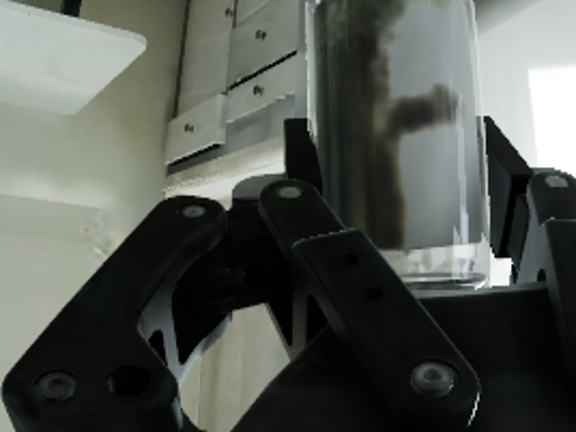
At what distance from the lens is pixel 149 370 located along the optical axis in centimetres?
8.5

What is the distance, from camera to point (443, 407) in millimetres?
74

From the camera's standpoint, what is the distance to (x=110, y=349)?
88mm

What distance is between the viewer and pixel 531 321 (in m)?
0.097

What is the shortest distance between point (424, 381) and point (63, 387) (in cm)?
4.6

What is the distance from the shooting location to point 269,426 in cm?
8.0

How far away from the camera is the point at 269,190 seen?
12.6 centimetres

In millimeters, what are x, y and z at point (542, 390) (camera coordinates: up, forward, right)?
(-24, 84, 35)

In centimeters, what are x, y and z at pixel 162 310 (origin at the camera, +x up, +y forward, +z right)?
(-1.5, 10.4, -2.0)

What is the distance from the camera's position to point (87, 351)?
0.087 meters

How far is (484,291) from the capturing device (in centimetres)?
10.5

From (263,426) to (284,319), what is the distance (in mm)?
49

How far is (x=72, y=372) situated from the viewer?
0.274ft

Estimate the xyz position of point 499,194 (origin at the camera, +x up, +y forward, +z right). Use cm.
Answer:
(0.4, 14.5, 4.8)
